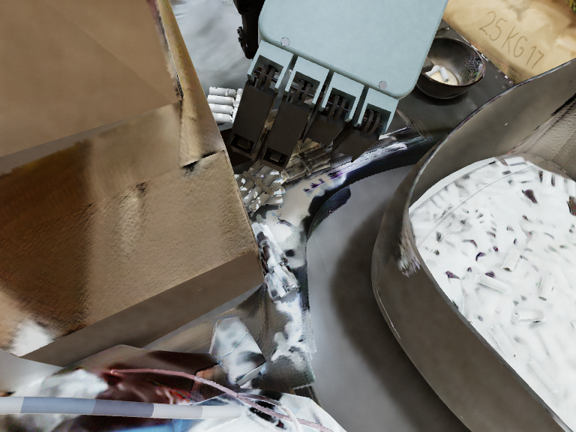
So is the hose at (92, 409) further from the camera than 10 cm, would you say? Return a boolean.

True

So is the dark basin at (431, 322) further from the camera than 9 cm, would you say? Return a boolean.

True

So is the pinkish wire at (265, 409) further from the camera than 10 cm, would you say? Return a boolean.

True

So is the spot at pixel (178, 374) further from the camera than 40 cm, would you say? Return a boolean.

False

